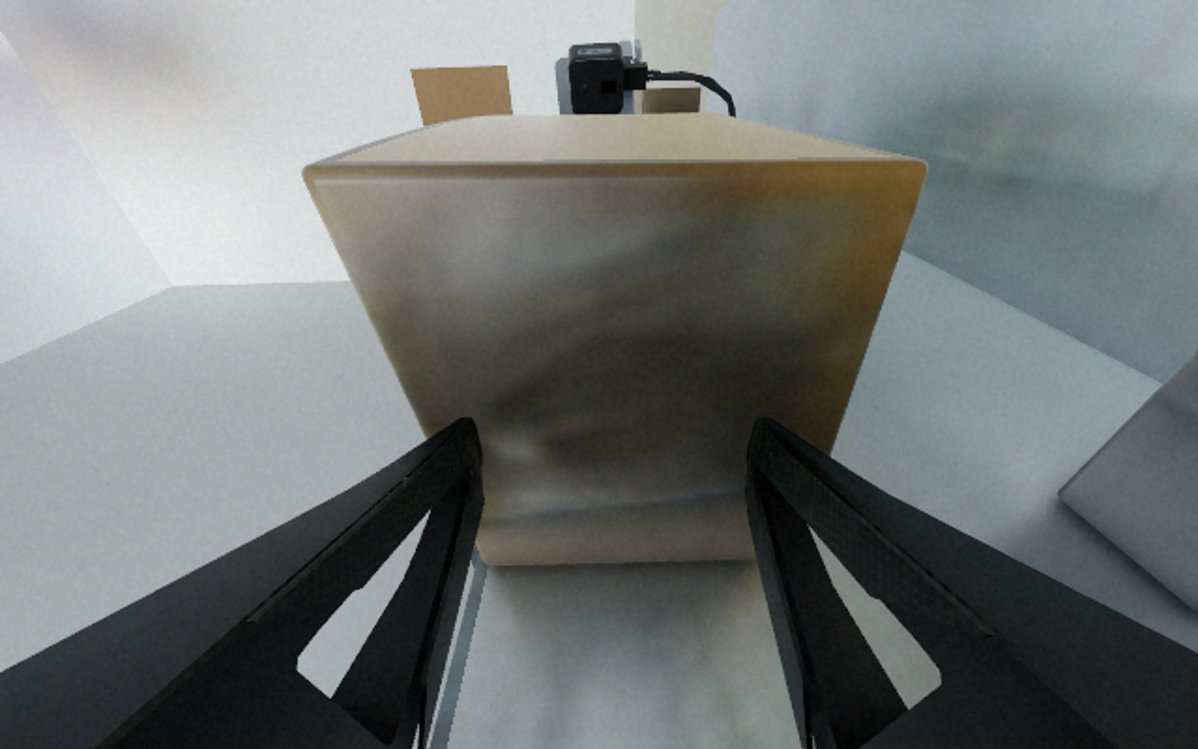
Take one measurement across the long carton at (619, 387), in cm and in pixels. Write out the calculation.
Physical size ≈ 15.5 cm
Opposite edges: (613, 114), (624, 561)
Size in pixels = √((624 − 613)² + (561 − 114)²) = 447 px
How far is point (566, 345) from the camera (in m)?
0.097
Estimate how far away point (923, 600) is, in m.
0.045
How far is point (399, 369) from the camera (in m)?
0.102
